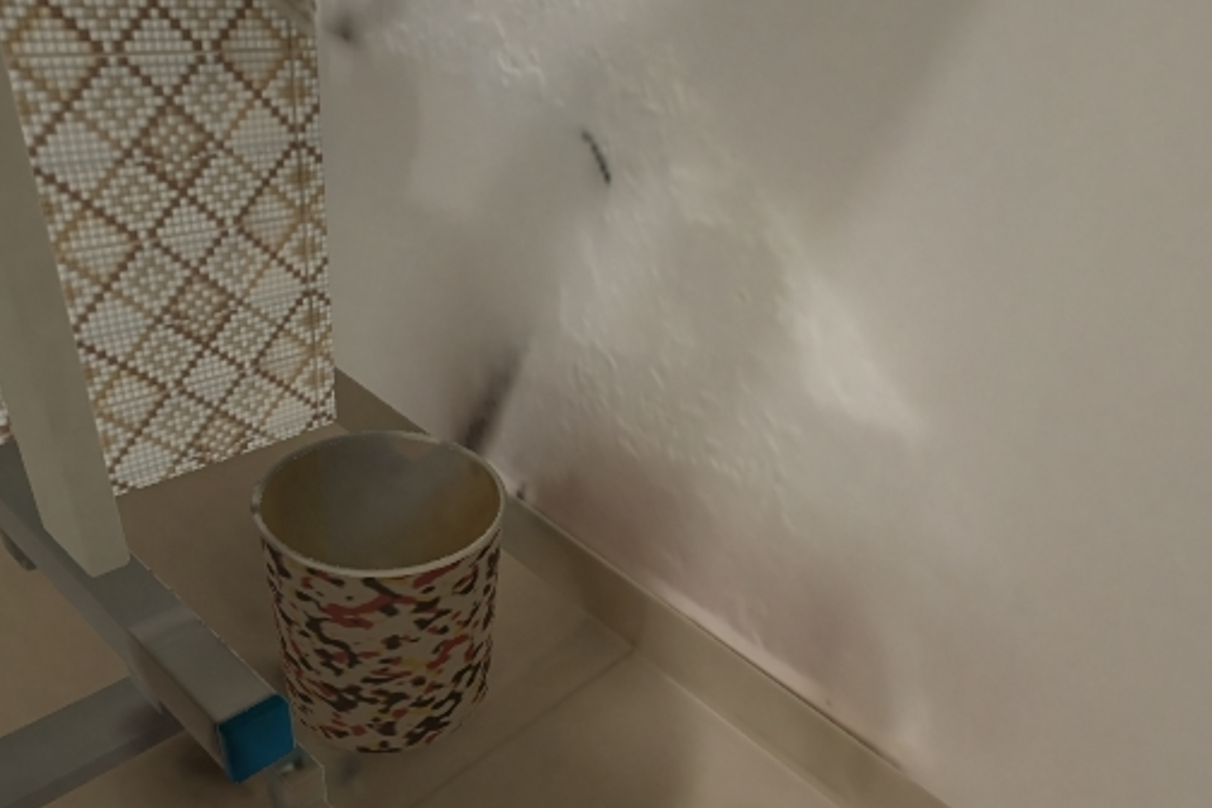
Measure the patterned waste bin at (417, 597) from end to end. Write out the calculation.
Actual size ≈ 32.7 cm
Opposite edges: (365, 430), (427, 744)
Size in pixels = √((427 − 365)² + (744 − 430)²) = 320 px
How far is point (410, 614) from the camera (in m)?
0.812
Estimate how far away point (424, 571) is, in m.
0.785
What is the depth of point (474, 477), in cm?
94.5
